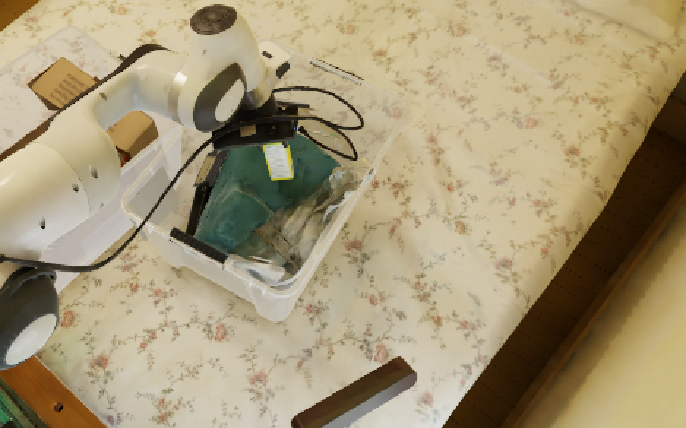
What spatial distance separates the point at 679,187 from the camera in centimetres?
246.3

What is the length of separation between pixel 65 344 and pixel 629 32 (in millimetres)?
1705

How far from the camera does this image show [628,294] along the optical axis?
191.3 cm

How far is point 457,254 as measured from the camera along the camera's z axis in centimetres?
141.4

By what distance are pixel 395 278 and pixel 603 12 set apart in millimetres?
1054

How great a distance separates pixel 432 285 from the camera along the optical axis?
137.1 centimetres

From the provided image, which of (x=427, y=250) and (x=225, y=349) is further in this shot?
(x=427, y=250)

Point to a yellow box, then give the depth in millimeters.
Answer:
(278,157), 1164 millimeters

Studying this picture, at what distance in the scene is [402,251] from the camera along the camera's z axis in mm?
1405

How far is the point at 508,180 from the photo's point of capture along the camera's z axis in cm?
152.1

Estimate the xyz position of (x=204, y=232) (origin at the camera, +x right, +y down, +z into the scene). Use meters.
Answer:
(-0.270, 0.037, 1.152)

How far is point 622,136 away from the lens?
5.282 feet

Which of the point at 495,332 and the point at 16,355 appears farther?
the point at 495,332

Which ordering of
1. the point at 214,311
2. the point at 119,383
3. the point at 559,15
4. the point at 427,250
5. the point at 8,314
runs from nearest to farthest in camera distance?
the point at 8,314 → the point at 119,383 → the point at 214,311 → the point at 427,250 → the point at 559,15

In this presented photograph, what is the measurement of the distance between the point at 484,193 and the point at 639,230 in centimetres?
119.1

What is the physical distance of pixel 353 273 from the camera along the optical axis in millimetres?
1382

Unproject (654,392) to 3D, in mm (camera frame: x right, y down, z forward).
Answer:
(552, 317, 1124)

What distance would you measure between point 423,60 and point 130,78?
1019 mm
